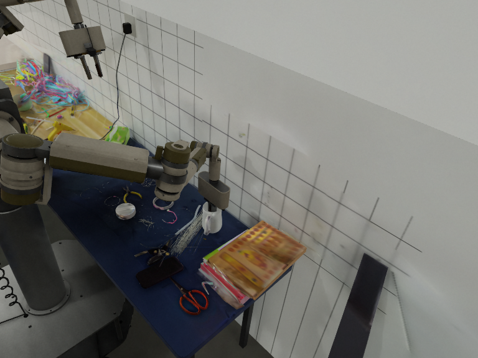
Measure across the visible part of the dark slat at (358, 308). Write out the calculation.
Physical size ≈ 9.6 cm
Opposite edges: (346, 305), (375, 314)
Size in the image = √((375 - 346)² + (314 - 305)²) = 30 px
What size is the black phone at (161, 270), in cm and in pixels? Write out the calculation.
Physical size ≈ 16.1 cm
Opposite edges: (138, 282), (180, 261)
Size in the image = √((180 - 138)² + (282 - 261)²) = 47 px
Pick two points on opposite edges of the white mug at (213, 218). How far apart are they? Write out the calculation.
Physical size ≈ 7.9 cm
Opposite edges: (202, 218), (222, 218)
Size in the image = 222 - 202 = 20 px
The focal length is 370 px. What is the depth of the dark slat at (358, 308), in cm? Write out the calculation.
Distance from the camera = focal length × physical size / size in the image = 370 × 9.6 / 30 = 118.4 cm
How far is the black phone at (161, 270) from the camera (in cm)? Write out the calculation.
Distance from the camera = focal length × physical size / size in the image = 370 × 16.1 / 47 = 126.7 cm
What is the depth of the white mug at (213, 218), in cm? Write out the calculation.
Distance from the camera = focal length × physical size / size in the image = 370 × 7.9 / 20 = 146.2 cm
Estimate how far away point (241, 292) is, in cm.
117.1
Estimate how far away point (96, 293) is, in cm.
165.1
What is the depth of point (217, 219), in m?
1.45
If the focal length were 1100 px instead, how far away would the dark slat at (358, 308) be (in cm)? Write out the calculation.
Distance from the camera = focal length × physical size / size in the image = 1100 × 9.6 / 30 = 352.0 cm
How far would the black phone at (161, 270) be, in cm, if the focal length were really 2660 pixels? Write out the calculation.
Distance from the camera = focal length × physical size / size in the image = 2660 × 16.1 / 47 = 911.2 cm
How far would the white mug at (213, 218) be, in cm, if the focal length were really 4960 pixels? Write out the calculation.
Distance from the camera = focal length × physical size / size in the image = 4960 × 7.9 / 20 = 1959.2 cm
